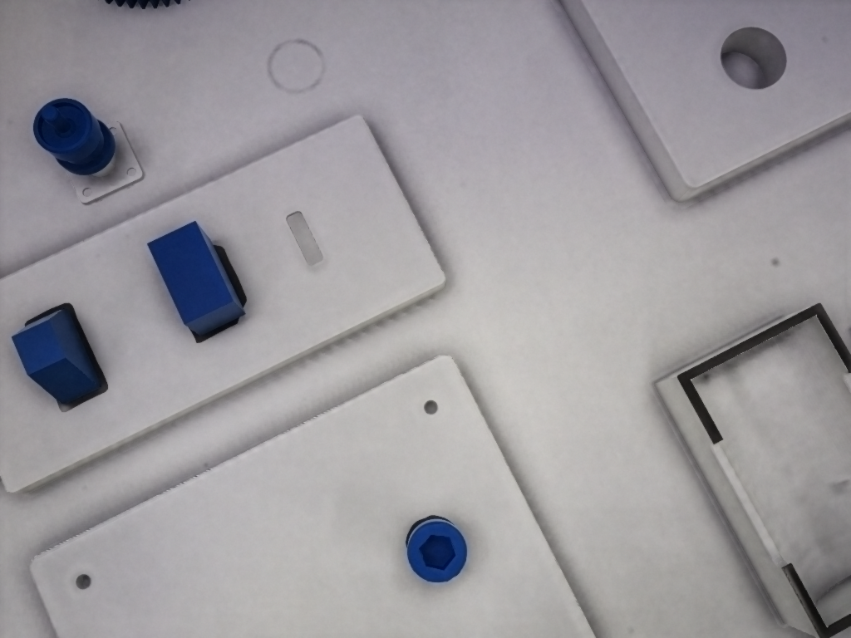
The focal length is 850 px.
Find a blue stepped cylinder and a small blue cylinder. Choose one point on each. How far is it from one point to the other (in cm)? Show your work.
Blue stepped cylinder: pixel (77, 130), depth ≈ 20.0 cm
Small blue cylinder: pixel (442, 547), depth ≈ 18.8 cm
Difference across the image ≈ 12.7 cm
Depth difference = 20.0 - 18.8 = 1.2 cm
Total distance = √(difference across the image² + depth difference²) = √(12.7² + 1.2²) = 12.8 cm
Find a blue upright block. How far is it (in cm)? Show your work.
Pixel: (48, 344)
Edge pixels: (37, 319), (72, 400)
Span in pixels = √((72 - 37)² + (400 - 319)²) = 88 px
True span ≈ 2.1 cm
Depth = focal length × true span / span in pixels = 850 × 2.1 / 88 = 20.3 cm
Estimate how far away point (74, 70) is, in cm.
22.8
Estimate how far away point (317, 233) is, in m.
0.213
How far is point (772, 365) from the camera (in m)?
0.216
